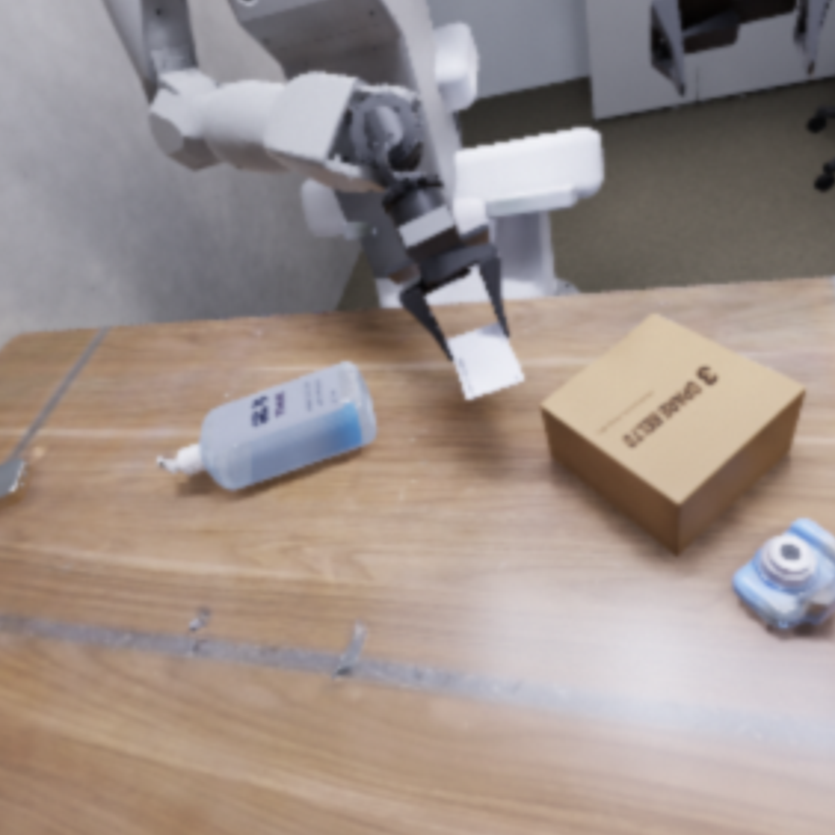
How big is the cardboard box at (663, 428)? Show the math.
Physical span ≈ 17.3 cm
Endpoints: (595, 493), (741, 355)
Span in the image = sqrt((741 - 595)^2 + (493 - 355)^2) = 201 px
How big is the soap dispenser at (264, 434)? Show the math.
Physical span ≈ 19.3 cm
Endpoints: (201, 457), (369, 397)
Span in the image = sqrt((369 - 201)^2 + (457 - 397)^2) = 178 px
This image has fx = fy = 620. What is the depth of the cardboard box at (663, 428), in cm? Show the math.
Depth = focal length * physical span / span in the image = 620 * 17.3 / 201 = 53.4 cm
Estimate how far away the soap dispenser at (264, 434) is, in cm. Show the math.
Depth = focal length * physical span / span in the image = 620 * 19.3 / 178 = 67.2 cm
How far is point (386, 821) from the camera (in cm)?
45.7
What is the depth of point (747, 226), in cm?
200.6
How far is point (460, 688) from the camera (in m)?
0.504
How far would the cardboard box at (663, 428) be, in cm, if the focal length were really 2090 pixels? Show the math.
Depth = focal length * physical span / span in the image = 2090 * 17.3 / 201 = 179.9 cm
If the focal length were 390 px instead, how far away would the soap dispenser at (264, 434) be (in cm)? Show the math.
Depth = focal length * physical span / span in the image = 390 * 19.3 / 178 = 42.3 cm
